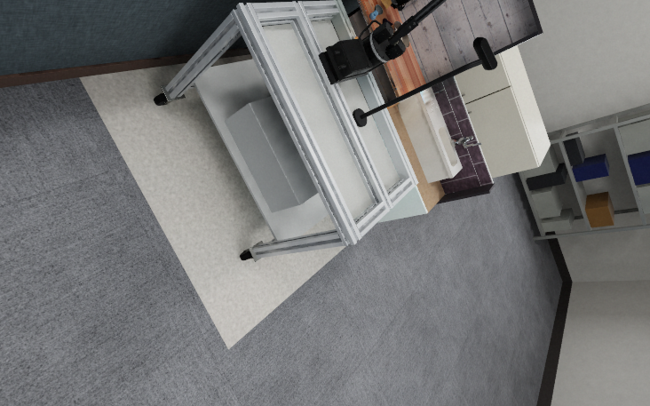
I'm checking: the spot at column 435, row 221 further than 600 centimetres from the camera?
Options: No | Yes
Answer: No
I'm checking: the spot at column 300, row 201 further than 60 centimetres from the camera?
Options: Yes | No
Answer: Yes
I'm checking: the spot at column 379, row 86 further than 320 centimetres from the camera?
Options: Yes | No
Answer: No
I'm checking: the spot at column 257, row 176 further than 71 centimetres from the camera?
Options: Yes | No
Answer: Yes
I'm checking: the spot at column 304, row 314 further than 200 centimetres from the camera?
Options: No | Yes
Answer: No
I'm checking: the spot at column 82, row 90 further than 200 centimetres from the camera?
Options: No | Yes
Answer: No
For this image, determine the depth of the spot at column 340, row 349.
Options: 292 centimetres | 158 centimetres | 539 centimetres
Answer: 158 centimetres
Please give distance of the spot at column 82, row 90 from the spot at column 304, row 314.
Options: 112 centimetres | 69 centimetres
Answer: 112 centimetres
